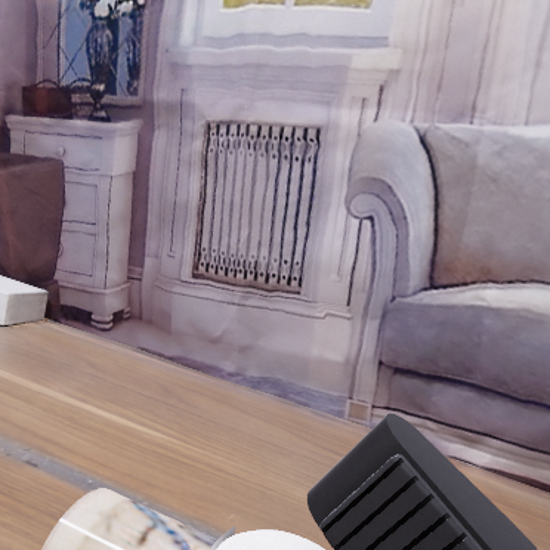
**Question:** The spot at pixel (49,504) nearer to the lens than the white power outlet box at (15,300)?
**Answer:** Yes.

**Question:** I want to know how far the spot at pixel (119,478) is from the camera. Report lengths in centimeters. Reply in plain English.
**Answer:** The z-distance from the camera to the spot at pixel (119,478) is 35.9cm.

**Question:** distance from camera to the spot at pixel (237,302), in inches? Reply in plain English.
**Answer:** The distance between the lens and the spot at pixel (237,302) is 23.3in.

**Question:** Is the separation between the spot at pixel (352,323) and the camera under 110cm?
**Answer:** Yes.

